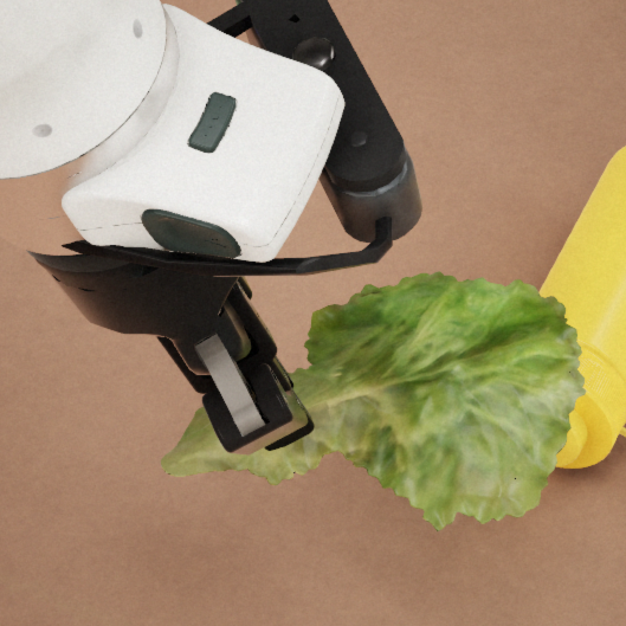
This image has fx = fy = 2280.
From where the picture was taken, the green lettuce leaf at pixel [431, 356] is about 0.926 metres away.
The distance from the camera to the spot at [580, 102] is 1.198 metres.
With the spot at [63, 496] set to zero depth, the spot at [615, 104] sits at 0.179 metres.
